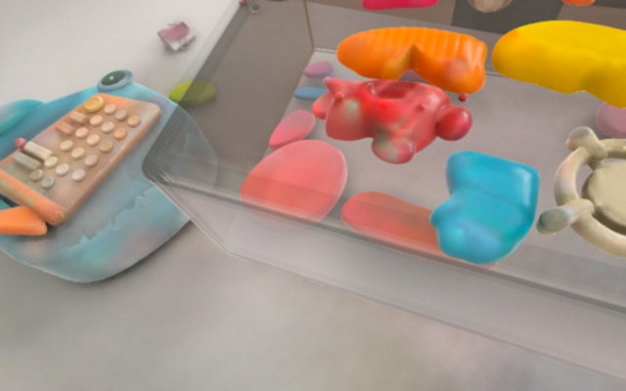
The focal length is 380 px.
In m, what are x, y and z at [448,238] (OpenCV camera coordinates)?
(0.055, 0.017, 0.154)

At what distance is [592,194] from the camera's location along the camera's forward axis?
15.6cm

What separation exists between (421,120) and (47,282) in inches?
13.13

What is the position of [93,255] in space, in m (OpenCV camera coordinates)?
(-0.160, 0.044, 0.278)

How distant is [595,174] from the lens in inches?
6.29

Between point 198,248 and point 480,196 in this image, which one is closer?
point 480,196

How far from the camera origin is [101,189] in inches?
10.90

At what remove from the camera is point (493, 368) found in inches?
9.76

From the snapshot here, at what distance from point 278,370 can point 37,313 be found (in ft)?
0.688

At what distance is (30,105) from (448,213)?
1.159 ft

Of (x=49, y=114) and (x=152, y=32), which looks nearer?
(x=49, y=114)

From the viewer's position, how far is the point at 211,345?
0.282 metres

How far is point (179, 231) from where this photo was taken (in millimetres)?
331

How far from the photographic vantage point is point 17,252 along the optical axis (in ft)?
0.875

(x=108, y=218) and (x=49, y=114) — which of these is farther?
(x=49, y=114)

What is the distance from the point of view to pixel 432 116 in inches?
6.99

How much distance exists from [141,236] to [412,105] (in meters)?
0.225
